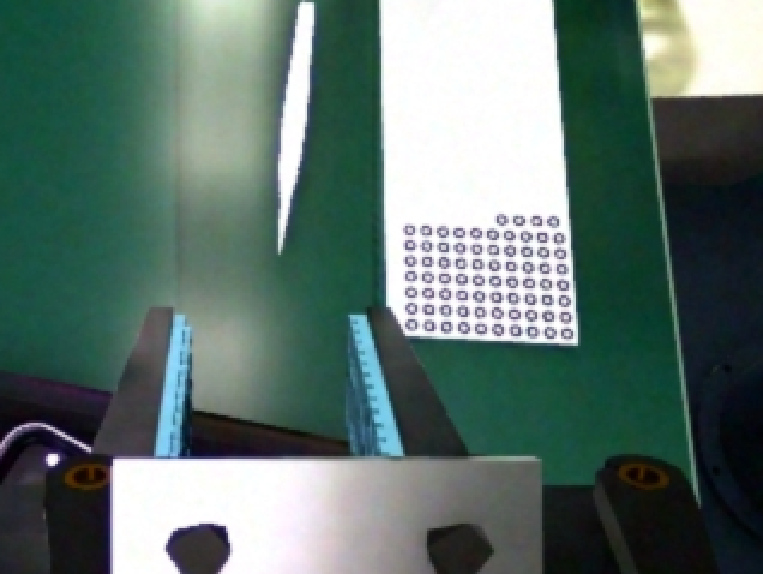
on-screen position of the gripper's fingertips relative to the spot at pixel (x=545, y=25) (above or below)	below
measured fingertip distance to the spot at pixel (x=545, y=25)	13 in
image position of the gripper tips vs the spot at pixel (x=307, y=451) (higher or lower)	higher
